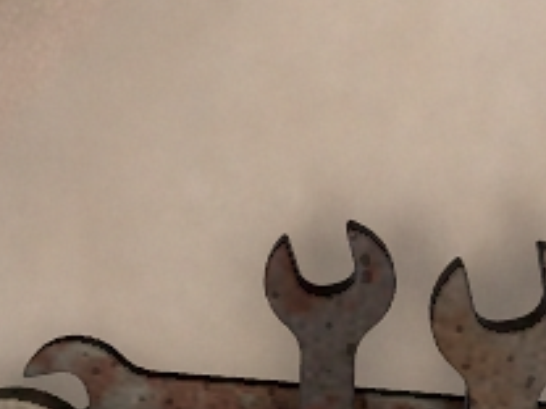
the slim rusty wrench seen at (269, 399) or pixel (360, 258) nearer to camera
pixel (360, 258)
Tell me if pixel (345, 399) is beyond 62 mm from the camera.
yep
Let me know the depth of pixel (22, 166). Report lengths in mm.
121 mm
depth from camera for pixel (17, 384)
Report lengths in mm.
134 mm
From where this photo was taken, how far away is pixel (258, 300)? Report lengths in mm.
124 mm
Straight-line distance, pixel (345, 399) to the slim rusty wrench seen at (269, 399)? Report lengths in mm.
20 mm
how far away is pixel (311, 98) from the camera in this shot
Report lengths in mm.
112 mm
